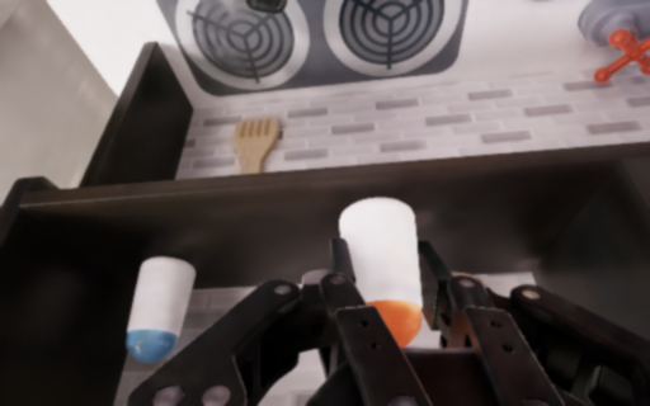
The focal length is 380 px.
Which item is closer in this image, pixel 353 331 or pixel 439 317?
pixel 353 331

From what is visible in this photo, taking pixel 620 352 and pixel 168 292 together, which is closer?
pixel 620 352

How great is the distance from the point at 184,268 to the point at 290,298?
0.502 feet

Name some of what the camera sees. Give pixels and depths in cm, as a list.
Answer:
- white shaker (156,292): 22.8 cm
- red cross-shaped tap handle (641,58): 29.4 cm
- wooden spatula (260,141): 36.2 cm

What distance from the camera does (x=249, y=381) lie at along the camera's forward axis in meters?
0.10

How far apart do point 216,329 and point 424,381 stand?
52 millimetres

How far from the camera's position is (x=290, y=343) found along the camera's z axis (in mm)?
118

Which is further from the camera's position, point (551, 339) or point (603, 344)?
point (551, 339)

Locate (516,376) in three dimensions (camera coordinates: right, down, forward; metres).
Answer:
(0.040, 0.036, 0.079)

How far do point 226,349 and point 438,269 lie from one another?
0.277 ft

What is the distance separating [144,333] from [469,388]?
192 millimetres

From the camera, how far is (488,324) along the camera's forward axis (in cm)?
9.7

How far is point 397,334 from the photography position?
0.14 meters

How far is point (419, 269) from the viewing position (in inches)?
6.20

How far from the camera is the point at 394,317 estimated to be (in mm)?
138

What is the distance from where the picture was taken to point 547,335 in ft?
0.40

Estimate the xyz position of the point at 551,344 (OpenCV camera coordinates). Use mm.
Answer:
(71, 44, 119)

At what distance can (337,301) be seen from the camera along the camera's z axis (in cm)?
11.1
